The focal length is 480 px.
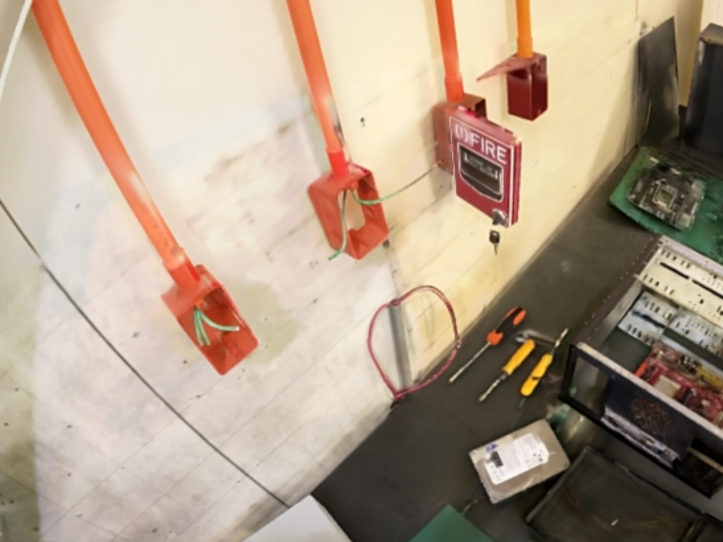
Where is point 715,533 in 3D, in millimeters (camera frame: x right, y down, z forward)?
(503, 398, 488)

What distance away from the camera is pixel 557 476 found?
2.194 ft

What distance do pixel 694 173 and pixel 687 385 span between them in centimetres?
69.1

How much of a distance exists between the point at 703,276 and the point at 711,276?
1.6 cm

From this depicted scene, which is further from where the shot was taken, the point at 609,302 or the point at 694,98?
the point at 694,98

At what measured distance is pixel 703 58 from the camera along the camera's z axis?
923 millimetres

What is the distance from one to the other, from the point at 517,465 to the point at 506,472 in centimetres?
2.0

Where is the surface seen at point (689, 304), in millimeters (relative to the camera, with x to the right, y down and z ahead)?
(527, 61, 644)

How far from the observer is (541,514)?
2.073ft

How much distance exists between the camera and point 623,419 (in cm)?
64.9

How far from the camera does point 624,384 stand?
23.67 inches

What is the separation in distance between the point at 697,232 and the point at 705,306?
40.2cm

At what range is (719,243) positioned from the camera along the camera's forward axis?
883 mm

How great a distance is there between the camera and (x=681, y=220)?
940 mm

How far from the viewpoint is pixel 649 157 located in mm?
1118

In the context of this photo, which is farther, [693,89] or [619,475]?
[693,89]

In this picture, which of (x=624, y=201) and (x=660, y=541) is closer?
(x=660, y=541)
